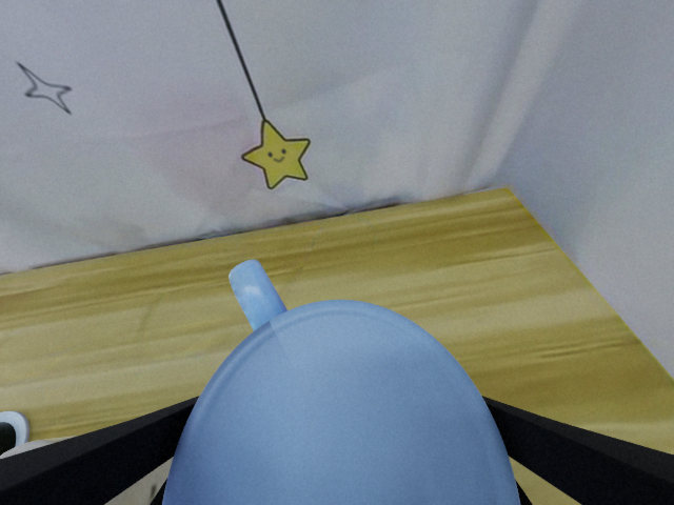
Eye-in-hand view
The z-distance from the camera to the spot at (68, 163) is 255 millimeters.
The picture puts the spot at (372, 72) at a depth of 227 millimeters.
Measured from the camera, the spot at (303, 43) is 211 millimeters away.
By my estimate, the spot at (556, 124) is 297 millimeters from the camera.
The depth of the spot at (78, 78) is 201 millimeters.
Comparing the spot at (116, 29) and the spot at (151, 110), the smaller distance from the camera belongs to the spot at (116, 29).
